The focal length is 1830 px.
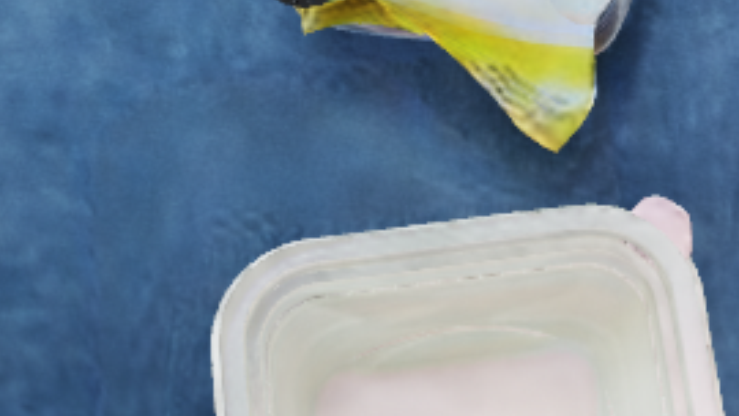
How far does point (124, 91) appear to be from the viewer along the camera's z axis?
52.7 cm

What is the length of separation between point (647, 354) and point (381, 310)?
6.8 centimetres

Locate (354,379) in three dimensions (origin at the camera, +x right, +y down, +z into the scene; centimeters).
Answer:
(-0.4, 4.6, 49.3)

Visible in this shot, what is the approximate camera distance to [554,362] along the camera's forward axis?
493 millimetres

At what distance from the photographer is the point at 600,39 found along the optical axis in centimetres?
50.6

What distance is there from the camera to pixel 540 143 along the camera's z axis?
49.7 centimetres

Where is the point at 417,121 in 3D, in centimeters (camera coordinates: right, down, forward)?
(1.4, -2.4, 52.1)

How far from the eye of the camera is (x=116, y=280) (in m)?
0.506

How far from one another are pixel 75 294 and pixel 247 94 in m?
0.075

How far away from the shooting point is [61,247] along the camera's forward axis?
0.510 meters

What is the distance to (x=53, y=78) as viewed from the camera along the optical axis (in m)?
0.529

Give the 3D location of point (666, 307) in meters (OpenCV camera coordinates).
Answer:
(0.073, 0.024, 0.446)

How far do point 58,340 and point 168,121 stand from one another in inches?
2.75

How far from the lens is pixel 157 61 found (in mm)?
530

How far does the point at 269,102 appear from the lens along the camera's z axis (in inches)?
20.65
